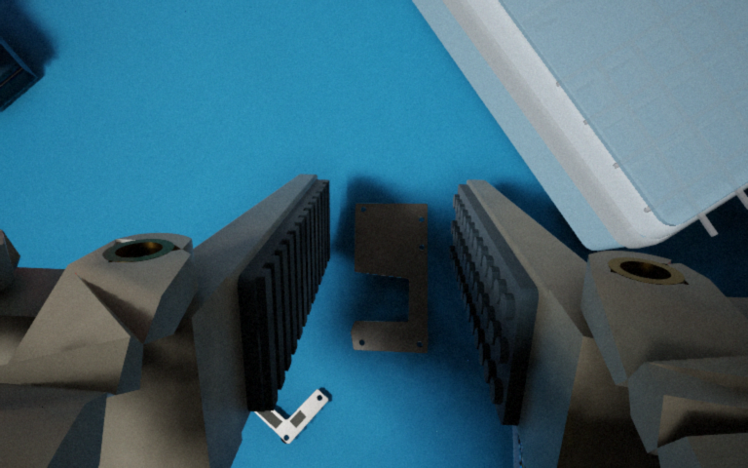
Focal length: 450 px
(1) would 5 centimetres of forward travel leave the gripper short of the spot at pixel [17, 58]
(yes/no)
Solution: no
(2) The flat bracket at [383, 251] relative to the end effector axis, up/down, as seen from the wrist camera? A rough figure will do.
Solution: down: 1 centimetre
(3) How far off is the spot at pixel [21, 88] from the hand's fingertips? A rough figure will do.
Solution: approximately 11 centimetres
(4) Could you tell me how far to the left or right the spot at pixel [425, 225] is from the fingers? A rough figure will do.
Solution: right: 1 centimetre
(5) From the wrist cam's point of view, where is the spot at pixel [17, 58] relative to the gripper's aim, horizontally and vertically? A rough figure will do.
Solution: left: 11 centimetres; up: 4 centimetres
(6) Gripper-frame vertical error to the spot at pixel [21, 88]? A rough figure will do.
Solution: up: 3 centimetres
